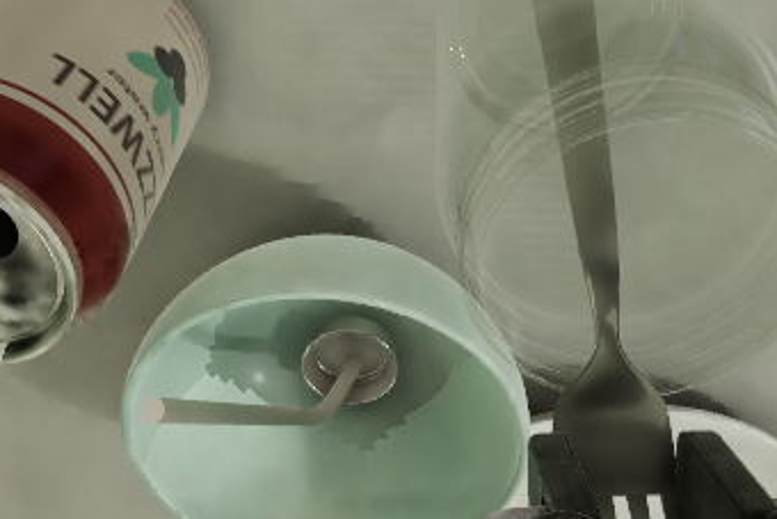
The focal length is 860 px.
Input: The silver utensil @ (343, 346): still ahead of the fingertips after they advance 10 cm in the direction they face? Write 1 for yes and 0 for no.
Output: 1
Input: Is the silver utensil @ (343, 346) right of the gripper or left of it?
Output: Left.
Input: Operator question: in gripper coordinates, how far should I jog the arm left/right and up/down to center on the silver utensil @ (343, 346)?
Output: Left: 7.0 cm and down: 2.5 cm.
